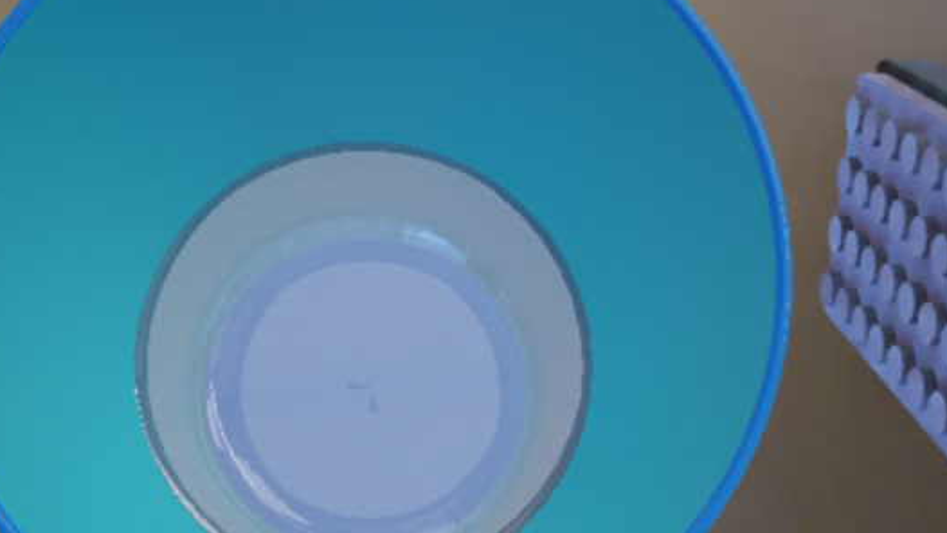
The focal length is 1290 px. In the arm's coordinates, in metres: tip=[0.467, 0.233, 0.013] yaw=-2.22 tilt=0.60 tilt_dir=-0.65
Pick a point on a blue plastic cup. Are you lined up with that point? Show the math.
Blue plastic cup: pixel (416, 350)
Spot straight below the gripper: (362, 273)
Offset right in the picture ≈ 0.007 m
Offset up in the picture ≈ -0.011 m
Picture right, in the arm's axes = (cos(yaw), sin(yaw)) = (cos(-2.22), sin(-2.22)) = (-0.605, -0.797)
Picture up, in the arm's axes = (-sin(yaw), cos(yaw)) = (0.797, -0.605)
Move = offset right · picture right + offset up · picture up = 0.007 · (-0.605, -0.797) + (-0.011) · (0.797, -0.605) = (-0.013, 0.001) m
Goal = tip + move = (0.467, 0.233) + (-0.013, 0.001) = (0.454, 0.234) m
Distance to move = √((-0.013)² + 0.001²) = 0.013 m
Lined up (within 0.02 m)? 0.013 < 0.02, so yes
